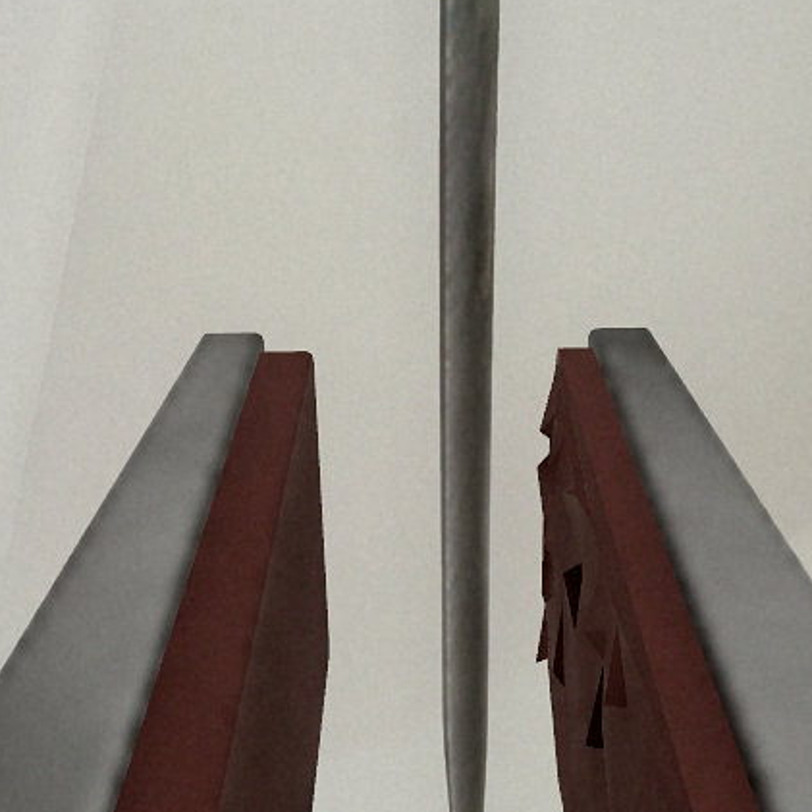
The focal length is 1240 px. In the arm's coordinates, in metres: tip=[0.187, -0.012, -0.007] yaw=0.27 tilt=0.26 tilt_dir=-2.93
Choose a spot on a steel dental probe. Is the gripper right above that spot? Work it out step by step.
Steel dental probe: pixel (469, 741)
Where the gripper would land: (512, 356)
Gap right in the picture: about -0.002 m
Gap up in the picture: about -0.035 m
Picture right, in the arm's axes = (cos(yaw), sin(yaw)) = (cos(0.27), sin(0.27)) = (0.964, 0.267)
Picture up, in the arm's axes = (-sin(yaw), cos(yaw)) = (-0.267, 0.964)
Move = gap right * picture right + gap up * picture up = -0.002 * (0.964, 0.267) + (-0.035) * (-0.267, 0.964) = (0.007, -0.034) m
Target = tip + move = (0.187, -0.012) + (0.007, -0.034) = (0.194, -0.046) m
Length of the move = sqrt(0.007^2 + (-0.034)^2) = 0.035 m
Lined up (within 0.02 m)? 0.035 >= 0.02, so no
